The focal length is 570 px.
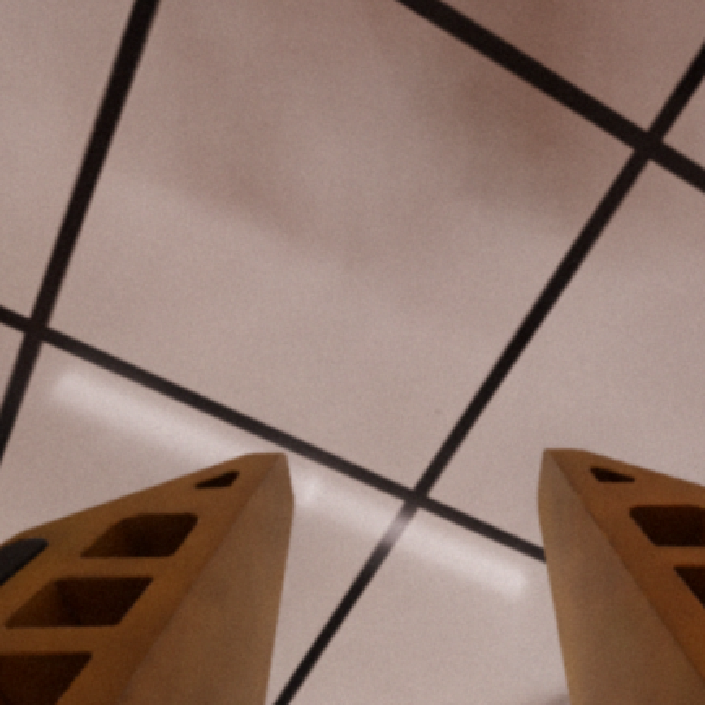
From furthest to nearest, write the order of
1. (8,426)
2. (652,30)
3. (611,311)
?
(8,426) → (611,311) → (652,30)

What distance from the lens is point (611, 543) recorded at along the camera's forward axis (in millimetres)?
60

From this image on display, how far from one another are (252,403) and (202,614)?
83 millimetres

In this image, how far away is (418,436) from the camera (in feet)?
0.468

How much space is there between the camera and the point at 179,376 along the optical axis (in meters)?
0.141

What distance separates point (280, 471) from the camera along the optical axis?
91 mm

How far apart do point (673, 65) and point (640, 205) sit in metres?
0.027

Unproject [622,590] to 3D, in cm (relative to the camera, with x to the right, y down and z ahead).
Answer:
(2.8, 2.4, 5.7)

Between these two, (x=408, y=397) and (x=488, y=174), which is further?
(x=408, y=397)

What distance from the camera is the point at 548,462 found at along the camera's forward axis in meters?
0.087

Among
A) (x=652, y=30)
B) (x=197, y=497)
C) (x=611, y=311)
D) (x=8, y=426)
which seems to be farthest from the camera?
(x=8, y=426)

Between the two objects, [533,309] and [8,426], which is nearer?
[533,309]

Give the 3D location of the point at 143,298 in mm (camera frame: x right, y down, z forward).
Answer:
(-46, -12, 134)

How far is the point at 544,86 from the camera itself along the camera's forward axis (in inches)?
4.33

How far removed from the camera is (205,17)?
0.363 feet

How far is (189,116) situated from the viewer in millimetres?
118

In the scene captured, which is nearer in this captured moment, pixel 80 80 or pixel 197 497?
pixel 197 497

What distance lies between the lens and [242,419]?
14.4 centimetres

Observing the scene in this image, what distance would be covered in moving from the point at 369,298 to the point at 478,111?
46mm

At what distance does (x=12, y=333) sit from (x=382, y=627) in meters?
0.124

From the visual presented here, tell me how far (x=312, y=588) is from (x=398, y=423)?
0.190 ft

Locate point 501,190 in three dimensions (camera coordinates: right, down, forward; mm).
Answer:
(32, -35, 118)

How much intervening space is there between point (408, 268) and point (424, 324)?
0.045 feet
